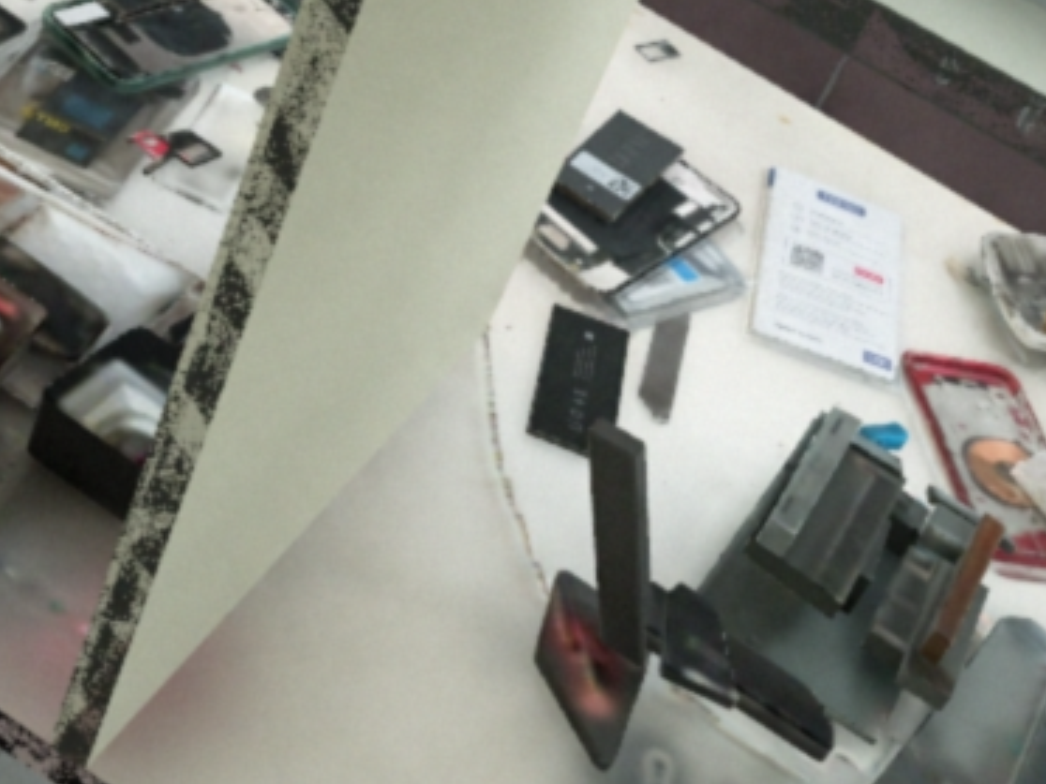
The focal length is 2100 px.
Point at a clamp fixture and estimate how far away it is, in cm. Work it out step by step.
Position in the image: (830, 515)
Opposite edges: (759, 498), (969, 642)
Size in the image = sqrt((969 - 759)**2 + (642 - 498)**2) = 255 px
True size ~ 11.6 cm
Distance from the camera = focal length * true size / size in the image = 2100 * 11.6 / 255 = 95.5 cm
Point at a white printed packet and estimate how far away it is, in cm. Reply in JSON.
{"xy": [808, 231], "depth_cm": 122.7}
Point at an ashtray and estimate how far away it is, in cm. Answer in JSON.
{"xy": [1013, 271], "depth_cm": 126.1}
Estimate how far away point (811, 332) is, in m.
1.152
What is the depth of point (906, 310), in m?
1.207
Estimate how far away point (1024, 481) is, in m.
1.100
